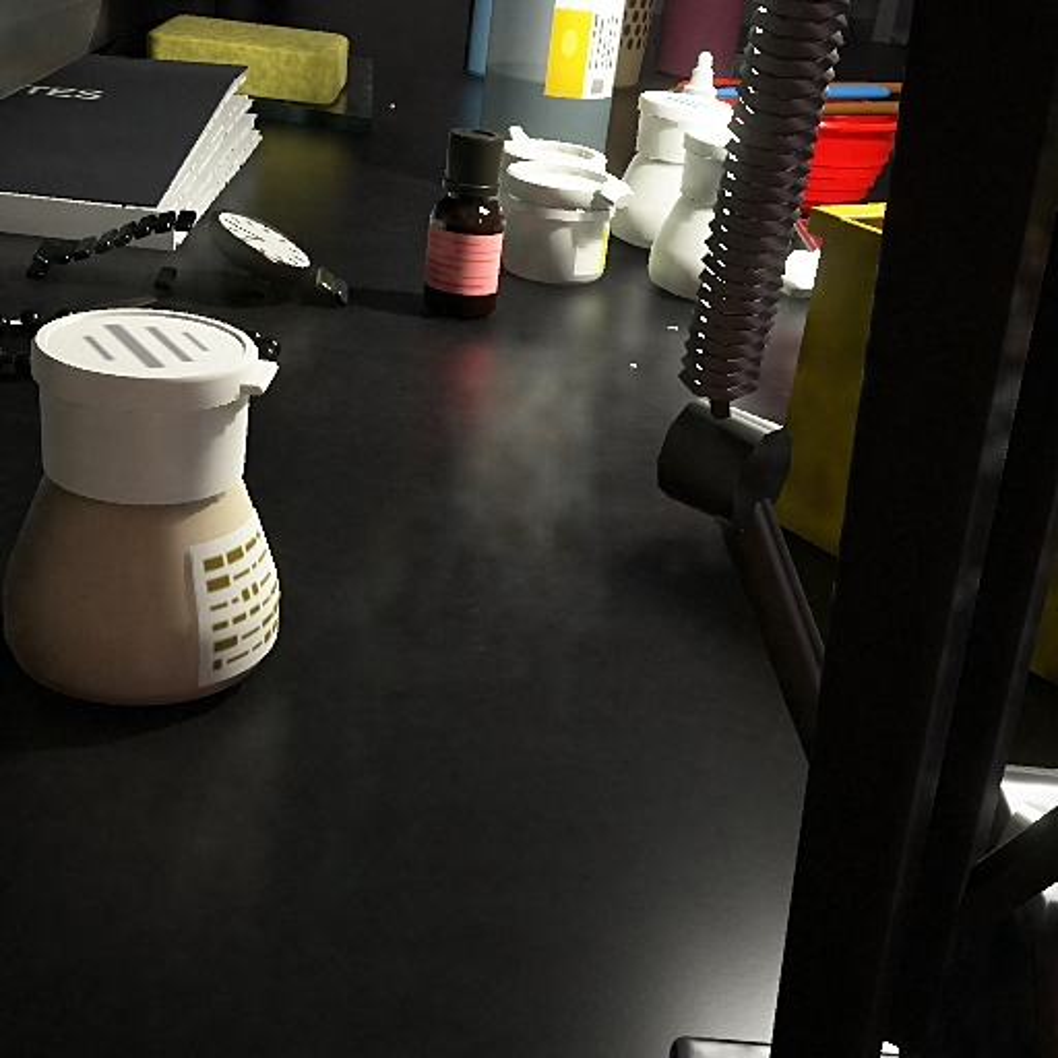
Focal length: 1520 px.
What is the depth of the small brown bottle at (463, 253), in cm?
49.4
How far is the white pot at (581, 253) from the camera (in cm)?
56.7
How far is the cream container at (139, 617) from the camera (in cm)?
27.1
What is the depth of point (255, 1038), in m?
0.203
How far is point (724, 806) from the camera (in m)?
0.266
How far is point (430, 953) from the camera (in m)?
0.222
